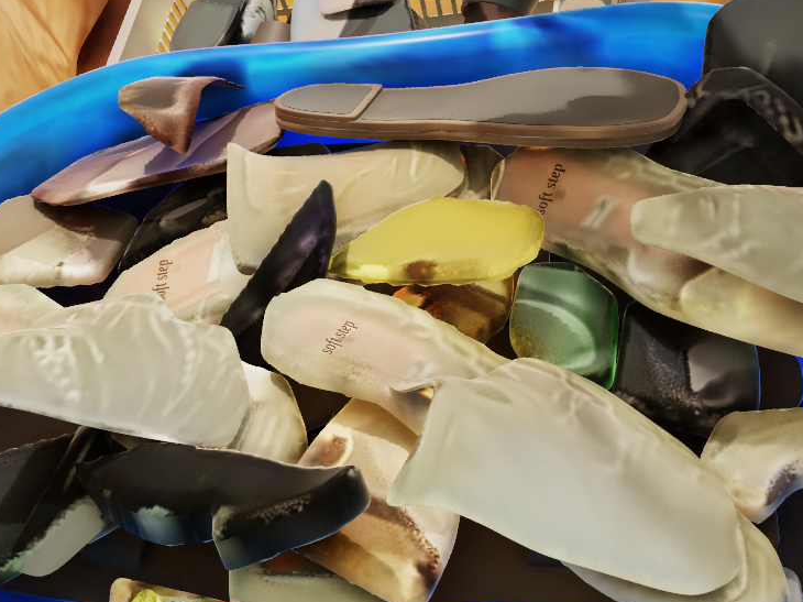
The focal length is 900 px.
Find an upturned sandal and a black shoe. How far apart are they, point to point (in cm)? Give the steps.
Upturned sandal: at (633, 108), depth ~ 46.3 cm
Black shoe: at (132, 490), depth ~ 39.9 cm
Offset in the image plane ~ 30.0 cm
Depth offset = 46.3 - 39.9 = 6.4 cm
Total distance = sqrt(offset in the image plane**2 + depth offset**2) = sqrt(30.0**2 + 6.4**2) = 30.7 cm
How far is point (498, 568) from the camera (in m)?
0.42
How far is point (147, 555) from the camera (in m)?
0.46
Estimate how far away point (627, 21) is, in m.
0.53
